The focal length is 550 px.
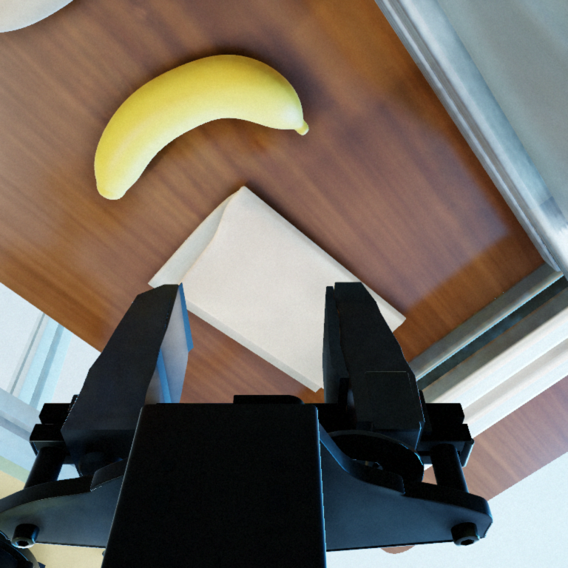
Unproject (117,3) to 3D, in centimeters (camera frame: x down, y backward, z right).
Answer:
(-10.4, -20.3, -6.1)

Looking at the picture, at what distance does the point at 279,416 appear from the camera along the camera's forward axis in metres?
0.083

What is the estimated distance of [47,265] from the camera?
0.823ft

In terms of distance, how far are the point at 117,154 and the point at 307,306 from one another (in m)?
0.120

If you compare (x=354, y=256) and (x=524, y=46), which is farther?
(x=354, y=256)

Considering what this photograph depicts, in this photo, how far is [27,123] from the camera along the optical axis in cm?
21.9

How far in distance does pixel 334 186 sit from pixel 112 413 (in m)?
0.165

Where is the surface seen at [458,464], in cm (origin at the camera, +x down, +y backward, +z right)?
(3.9, -11.8, 3.8)

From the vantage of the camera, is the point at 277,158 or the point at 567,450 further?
the point at 567,450

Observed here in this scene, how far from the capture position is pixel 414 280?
0.935 feet

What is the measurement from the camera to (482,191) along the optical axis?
0.265 m

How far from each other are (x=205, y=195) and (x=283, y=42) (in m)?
0.072

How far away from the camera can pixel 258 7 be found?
0.210 metres

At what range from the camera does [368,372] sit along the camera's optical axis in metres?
0.125

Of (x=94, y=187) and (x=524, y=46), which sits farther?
(x=94, y=187)

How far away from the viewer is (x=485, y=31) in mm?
161

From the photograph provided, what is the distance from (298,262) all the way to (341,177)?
4.5 centimetres

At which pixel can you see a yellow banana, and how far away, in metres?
(167, 103), 0.196 metres
